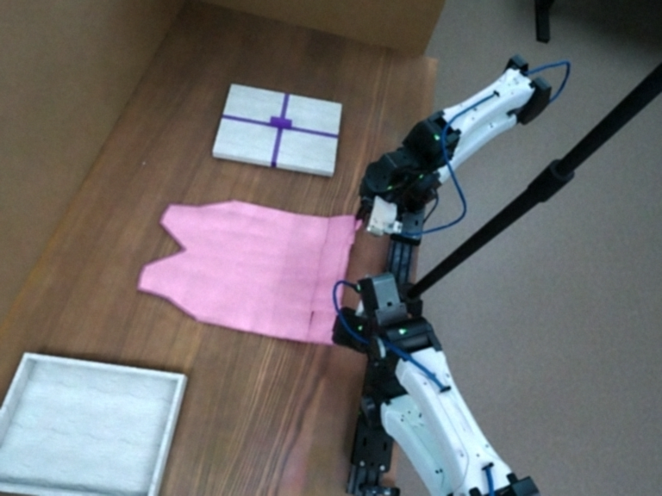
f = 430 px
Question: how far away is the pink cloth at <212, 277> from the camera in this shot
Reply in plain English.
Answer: It's about 93.6cm away.

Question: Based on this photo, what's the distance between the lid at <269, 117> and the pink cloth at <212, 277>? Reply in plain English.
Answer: Around 46.4cm.

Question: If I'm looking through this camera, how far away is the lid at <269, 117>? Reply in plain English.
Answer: Maybe 112.7cm.

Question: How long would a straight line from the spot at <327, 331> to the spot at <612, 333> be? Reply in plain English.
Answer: Roughly 159.2cm in a straight line.

